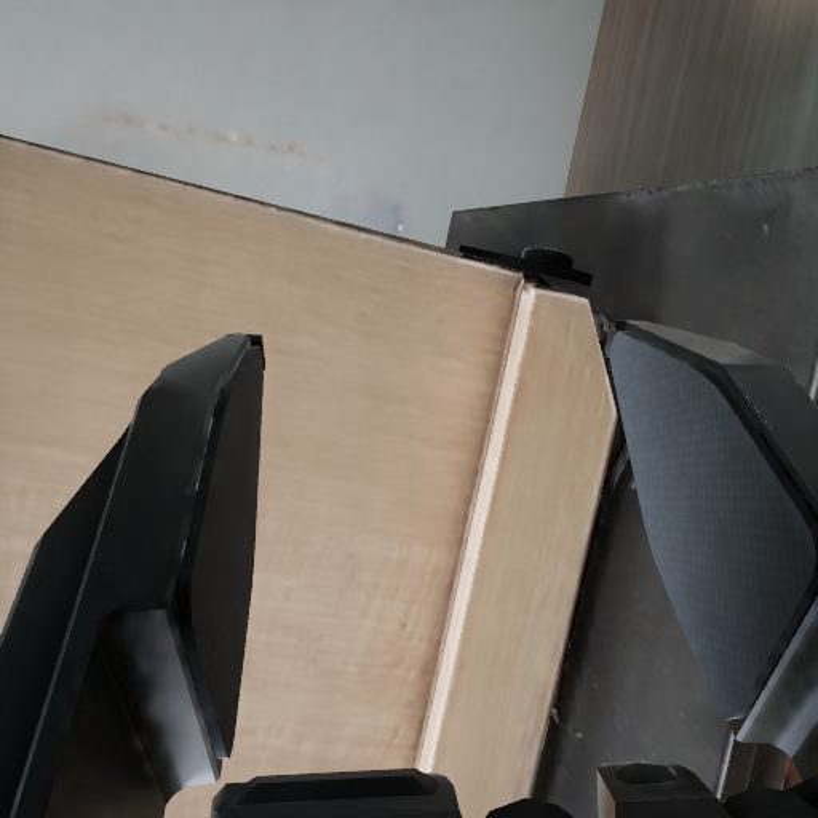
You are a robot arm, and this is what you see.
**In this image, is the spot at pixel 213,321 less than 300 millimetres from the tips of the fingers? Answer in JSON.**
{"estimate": true}

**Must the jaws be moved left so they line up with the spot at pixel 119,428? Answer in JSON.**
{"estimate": true}

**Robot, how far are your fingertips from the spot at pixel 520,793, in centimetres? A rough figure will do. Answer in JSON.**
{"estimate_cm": 18}

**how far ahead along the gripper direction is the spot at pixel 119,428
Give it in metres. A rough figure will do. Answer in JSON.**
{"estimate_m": 0.07}

